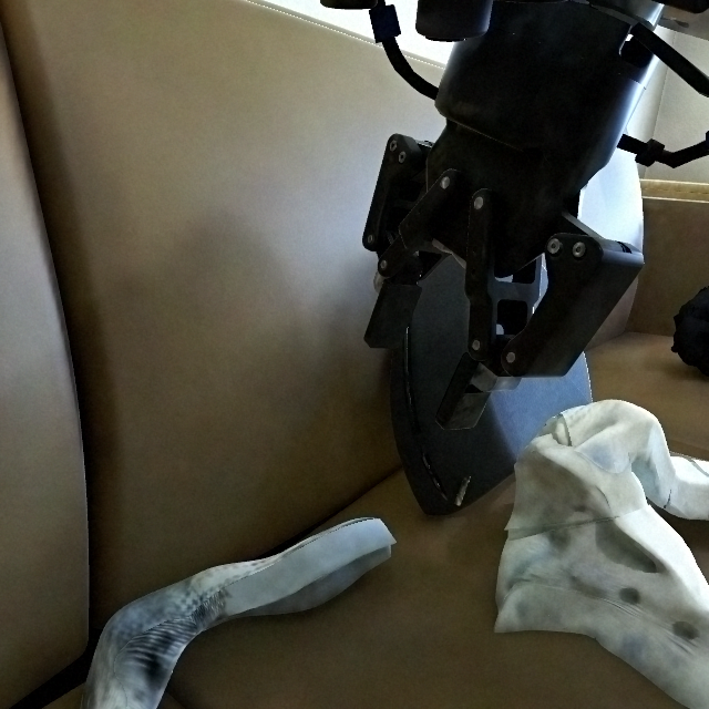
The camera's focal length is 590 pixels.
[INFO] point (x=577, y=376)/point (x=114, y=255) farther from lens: Point (x=577, y=376).
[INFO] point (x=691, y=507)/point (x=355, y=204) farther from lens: Point (x=355, y=204).
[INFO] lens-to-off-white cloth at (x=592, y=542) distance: 36.4 centimeters.
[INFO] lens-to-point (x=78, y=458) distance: 37.4 centimeters.
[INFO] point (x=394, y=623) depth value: 39.9 centimeters.
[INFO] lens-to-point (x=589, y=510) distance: 36.2 centimeters.
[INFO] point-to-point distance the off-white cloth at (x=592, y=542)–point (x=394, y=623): 14.0 centimeters.
